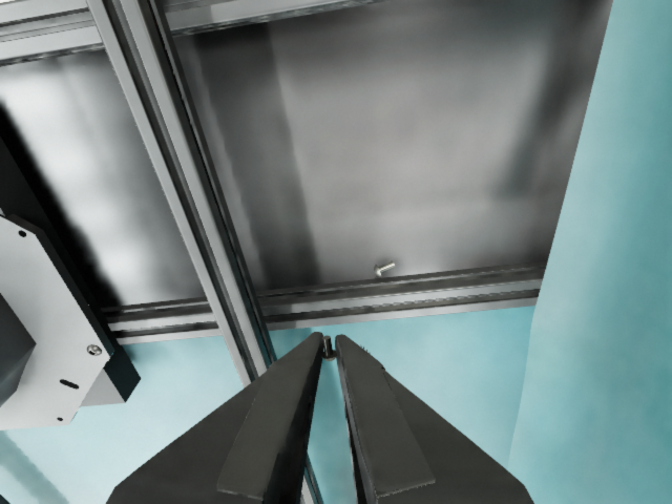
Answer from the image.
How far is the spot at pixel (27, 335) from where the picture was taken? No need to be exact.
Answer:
20 cm
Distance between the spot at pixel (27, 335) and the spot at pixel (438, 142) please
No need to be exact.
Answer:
26 cm
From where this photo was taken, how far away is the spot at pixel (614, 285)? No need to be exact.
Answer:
17 cm
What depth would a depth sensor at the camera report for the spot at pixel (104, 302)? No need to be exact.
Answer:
24 cm
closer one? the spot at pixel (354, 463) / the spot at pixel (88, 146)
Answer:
The spot at pixel (354, 463)
